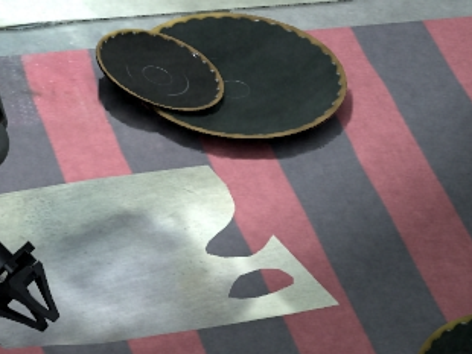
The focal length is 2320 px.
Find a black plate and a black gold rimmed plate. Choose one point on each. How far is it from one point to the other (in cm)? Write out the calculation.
Black plate: at (166, 79), depth ≈ 362.8 cm
Black gold rimmed plate: at (265, 85), depth ≈ 366.3 cm
Offset across the image ≈ 15.9 cm
Depth offset = 366.3 − 362.8 = 3.5 cm
Distance = √(offset across the image² + depth offset²) = √(15.9² + 3.5²) = 16.3 cm
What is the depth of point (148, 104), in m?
3.540
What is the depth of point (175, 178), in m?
3.474
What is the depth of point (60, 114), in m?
3.591
